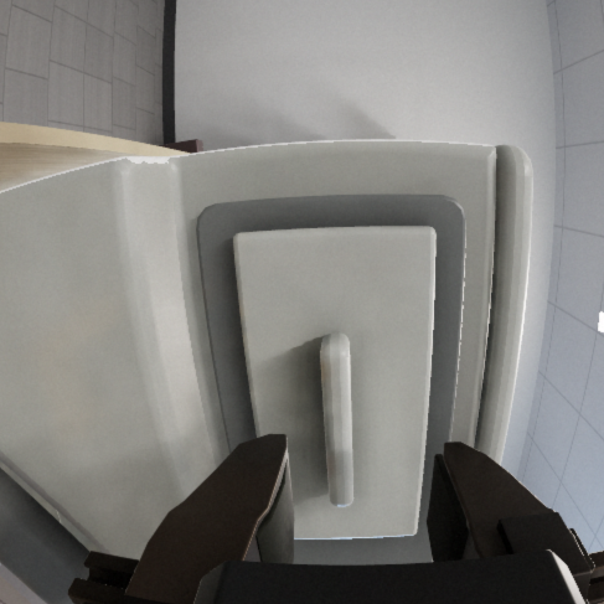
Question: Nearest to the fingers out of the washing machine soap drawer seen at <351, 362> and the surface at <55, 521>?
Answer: washing machine soap drawer seen at <351, 362>

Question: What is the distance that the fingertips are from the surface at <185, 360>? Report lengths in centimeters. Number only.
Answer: 5.5

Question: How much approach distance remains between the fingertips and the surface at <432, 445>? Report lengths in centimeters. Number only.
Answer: 2.3

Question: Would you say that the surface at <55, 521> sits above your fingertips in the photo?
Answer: no

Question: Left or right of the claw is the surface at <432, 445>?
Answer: right

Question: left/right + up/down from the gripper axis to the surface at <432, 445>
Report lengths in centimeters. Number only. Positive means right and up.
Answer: [2.3, -1.2]

